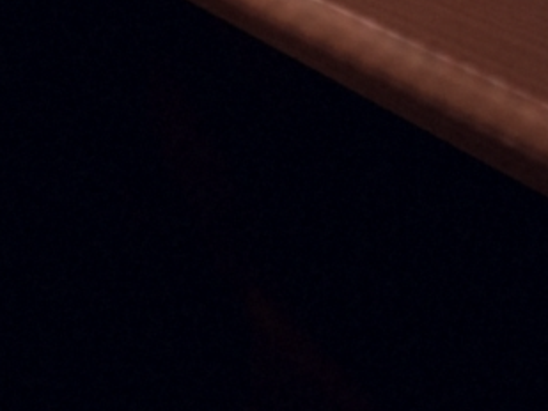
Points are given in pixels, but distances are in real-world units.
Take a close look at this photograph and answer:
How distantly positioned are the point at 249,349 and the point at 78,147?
12.9 centimetres

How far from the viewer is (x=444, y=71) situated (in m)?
0.200

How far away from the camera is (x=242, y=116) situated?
1.452 feet

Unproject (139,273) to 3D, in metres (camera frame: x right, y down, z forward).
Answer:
(-0.045, 0.023, 0.502)

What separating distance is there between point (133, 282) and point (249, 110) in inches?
3.72

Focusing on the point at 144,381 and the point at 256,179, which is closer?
the point at 256,179

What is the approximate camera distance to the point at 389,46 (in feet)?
0.693

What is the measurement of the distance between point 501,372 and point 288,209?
0.102 meters

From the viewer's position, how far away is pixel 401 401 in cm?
36.6

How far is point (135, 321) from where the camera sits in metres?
0.503

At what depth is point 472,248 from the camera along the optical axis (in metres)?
0.344

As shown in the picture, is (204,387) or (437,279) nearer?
(437,279)

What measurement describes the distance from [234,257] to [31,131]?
112 mm

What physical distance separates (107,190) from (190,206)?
0.219ft

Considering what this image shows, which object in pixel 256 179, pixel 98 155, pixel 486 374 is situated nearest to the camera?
pixel 486 374

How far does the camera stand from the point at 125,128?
0.517 metres

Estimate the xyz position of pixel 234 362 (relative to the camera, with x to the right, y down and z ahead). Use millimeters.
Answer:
(-11, 46, 441)

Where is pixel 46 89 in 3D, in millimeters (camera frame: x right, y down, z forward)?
(-78, -40, 515)

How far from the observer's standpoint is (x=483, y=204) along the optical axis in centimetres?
34.1

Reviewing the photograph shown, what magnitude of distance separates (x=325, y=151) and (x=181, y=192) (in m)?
0.087

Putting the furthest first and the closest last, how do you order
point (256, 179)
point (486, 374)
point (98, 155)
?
point (98, 155) > point (256, 179) > point (486, 374)

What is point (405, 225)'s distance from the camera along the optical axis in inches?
14.46

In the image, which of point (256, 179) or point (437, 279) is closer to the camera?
point (437, 279)
